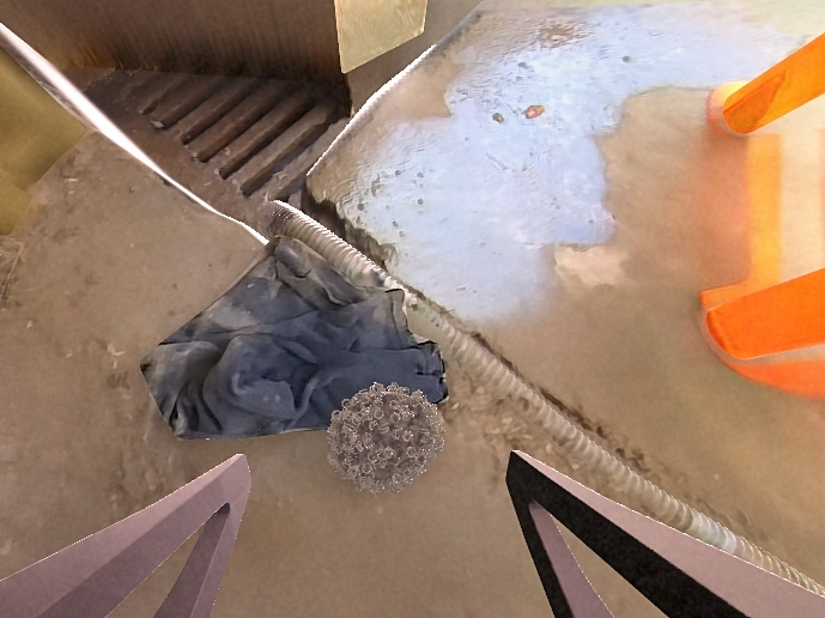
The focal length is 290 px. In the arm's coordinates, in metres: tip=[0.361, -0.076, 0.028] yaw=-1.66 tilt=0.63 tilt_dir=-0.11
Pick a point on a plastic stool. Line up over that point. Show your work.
Plastic stool: at (778, 308)
Where the gripper would land: (375, 447)
Gap right in the picture: about 0.274 m
Gap up in the picture: about 0.085 m
Picture right, in the arm's axes = (cos(yaw), sin(yaw)) = (cos(-1.66), sin(-1.66)) = (-0.089, -0.996)
Picture up, in the arm's axes = (-sin(yaw), cos(yaw)) = (0.996, -0.089)
Move = gap right * picture right + gap up * picture up = 0.274 * (-0.089, -0.996) + 0.085 * (0.996, -0.089) = (0.060, -0.280) m
Goal = tip + move = (0.361, -0.076) + (0.060, -0.280) = (0.421, -0.356) m
Length of the move = sqrt(0.060^2 + (-0.280)^2) = 0.286 m
Lined up before the move (within 0.02 m)? 0.286 >= 0.02, so no
